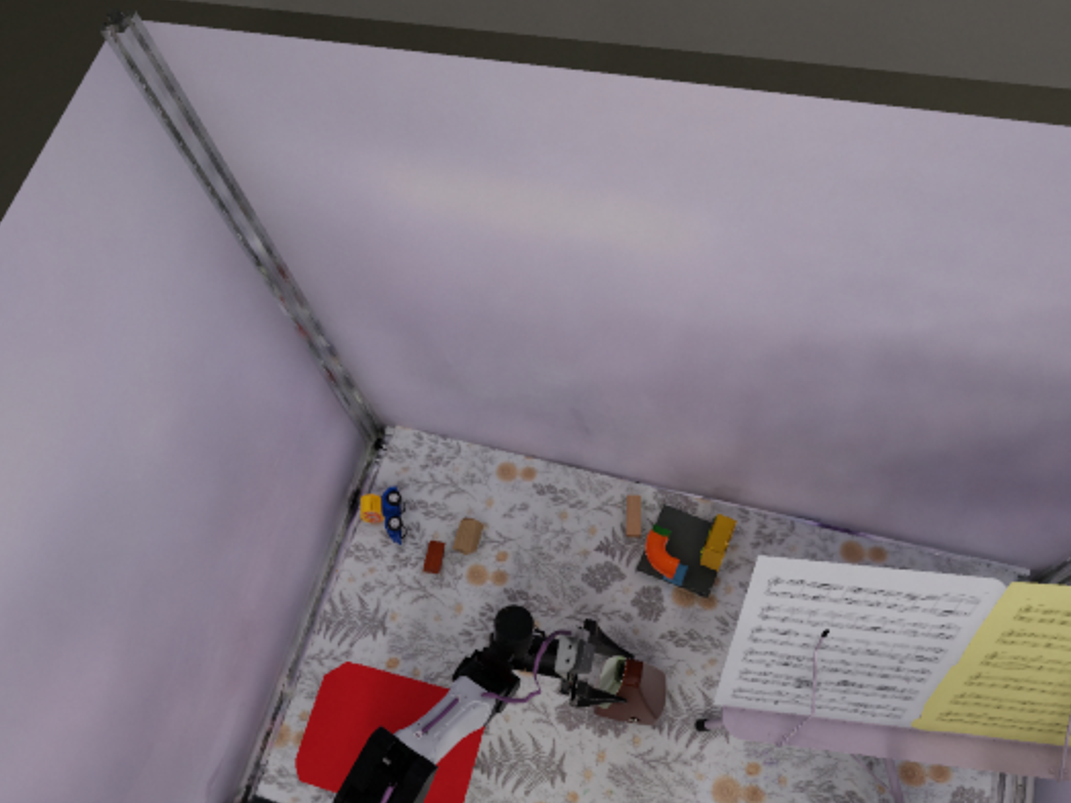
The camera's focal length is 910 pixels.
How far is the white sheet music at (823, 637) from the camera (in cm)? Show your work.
Real size ≈ 21.1 cm
Opposite edges: (735, 627), (962, 654)
Size in the image = sqrt((962 - 735)^2 + (654 - 627)^2) = 229 px
Distance from the camera = focal length * real size / size in the image = 910 * 21.1 / 229 = 83.8 cm
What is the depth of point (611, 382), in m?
1.332
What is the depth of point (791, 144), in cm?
81.0
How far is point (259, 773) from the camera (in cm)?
158.7
